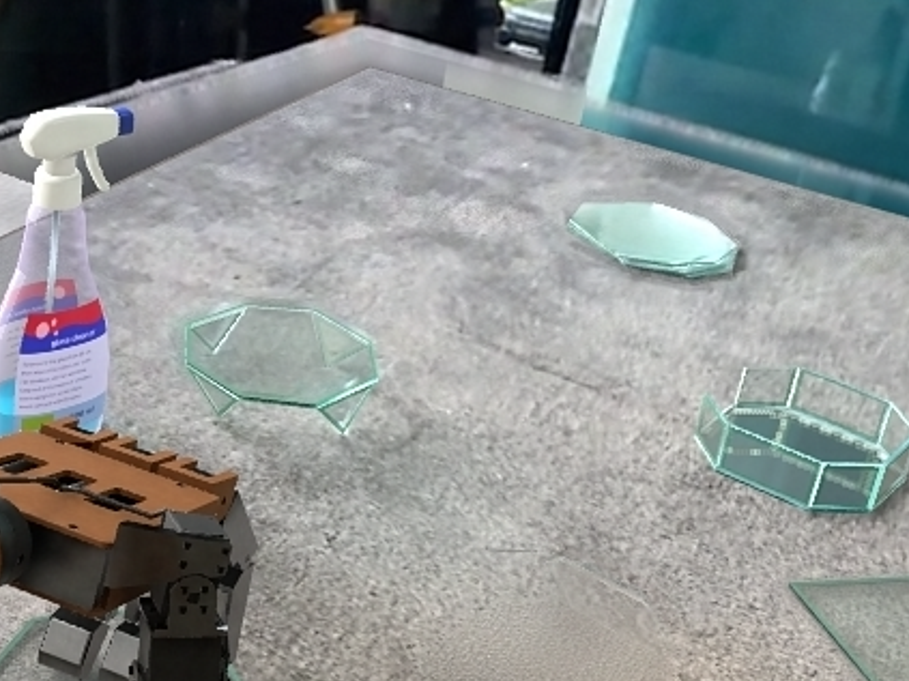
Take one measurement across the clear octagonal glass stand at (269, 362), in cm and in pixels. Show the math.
Actual size ≈ 14.9 cm
Edge pixels: (185, 351), (377, 377)
Size in pixels = √((377 - 185)² + (377 - 351)²) = 194 px
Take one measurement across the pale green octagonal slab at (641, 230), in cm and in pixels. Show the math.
Actual size ≈ 15.9 cm
Edge pixels: (571, 217), (732, 249)
Size in pixels = √((732 - 571)² + (249 - 217)²) = 164 px
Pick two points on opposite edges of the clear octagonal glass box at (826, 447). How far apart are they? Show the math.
Actual size ≈ 16.1 cm
Edge pixels: (702, 399), (906, 479)
Size in pixels = √((906 - 702)² + (479 - 399)²) = 219 px
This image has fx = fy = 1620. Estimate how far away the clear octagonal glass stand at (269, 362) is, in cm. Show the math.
Distance = focal length · actual size / size in pixels = 1620 · 14.9 / 194 = 124.4 cm
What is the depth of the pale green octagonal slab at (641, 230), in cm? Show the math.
Distance = focal length · actual size / size in pixels = 1620 · 15.9 / 164 = 157.1 cm
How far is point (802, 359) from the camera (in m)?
1.428
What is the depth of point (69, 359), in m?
1.129
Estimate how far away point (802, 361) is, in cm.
142.4
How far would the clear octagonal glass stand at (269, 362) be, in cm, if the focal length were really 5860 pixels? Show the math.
Distance = focal length · actual size / size in pixels = 5860 · 14.9 / 194 = 450.1 cm
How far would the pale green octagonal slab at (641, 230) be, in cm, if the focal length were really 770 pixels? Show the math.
Distance = focal length · actual size / size in pixels = 770 · 15.9 / 164 = 74.7 cm
